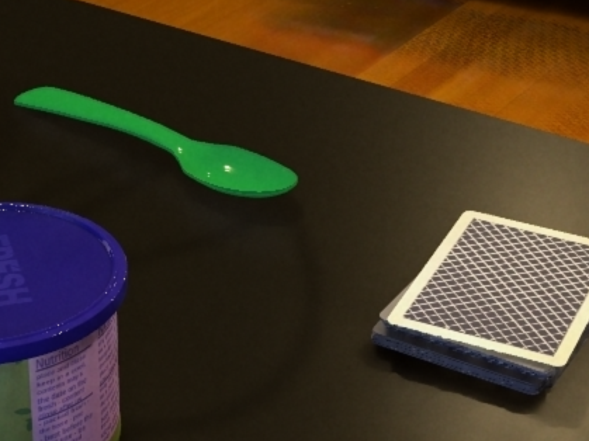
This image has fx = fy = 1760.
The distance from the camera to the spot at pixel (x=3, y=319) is 20.3 inches.
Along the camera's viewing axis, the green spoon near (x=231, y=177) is 28.5 inches out.
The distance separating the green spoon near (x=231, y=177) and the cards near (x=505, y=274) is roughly 5.6 inches.
